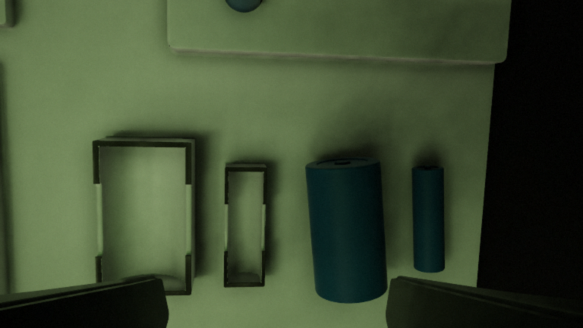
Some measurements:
Input: For the next grasp on the thin blue rod at column 425, row 207, shift left or shift right?
A: left B: right
Output: B
Input: For the next grasp on the thick blue cylinder at column 338, row 219, shift left or shift right?
A: left B: right
Output: B
Input: For the next grasp on the spot at column 544, row 167, shift left or shift right?
A: right B: left
Output: A
Input: For the next grasp on the spot at column 470, row 228, shift left or shift right?
A: left B: right
Output: B
Input: For the next grasp on the spot at column 29, row 175, shift left or shift right?
A: right B: left
Output: B
Input: Need depth of the thin blue rod at column 425, row 207 from the camera.
A: 0.215 m B: 0.151 m
Output: A
Input: Approach-axis distance from fingertips to the thick blue cylinder at column 338, row 219, please.
A: 0.082 m B: 0.166 m
Output: A
Input: How far away along the pointing direction is the spot at column 544, row 167 from the gripper fingertips?
A: 0.253 m B: 0.882 m C: 0.135 m D: 0.472 m
Output: C
